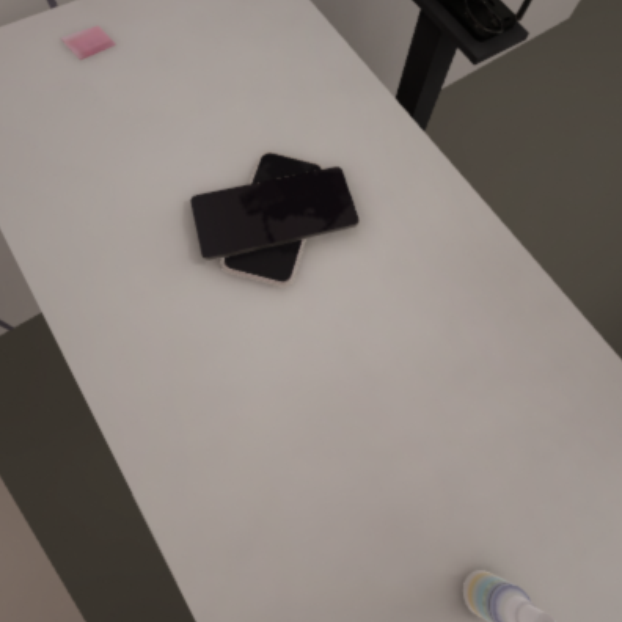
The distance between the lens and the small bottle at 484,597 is 412 mm.
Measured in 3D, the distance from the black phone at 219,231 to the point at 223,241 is 12 mm.
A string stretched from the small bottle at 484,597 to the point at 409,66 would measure 728 mm.
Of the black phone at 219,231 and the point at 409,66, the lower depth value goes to the black phone at 219,231.
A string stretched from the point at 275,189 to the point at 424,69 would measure 400 mm.
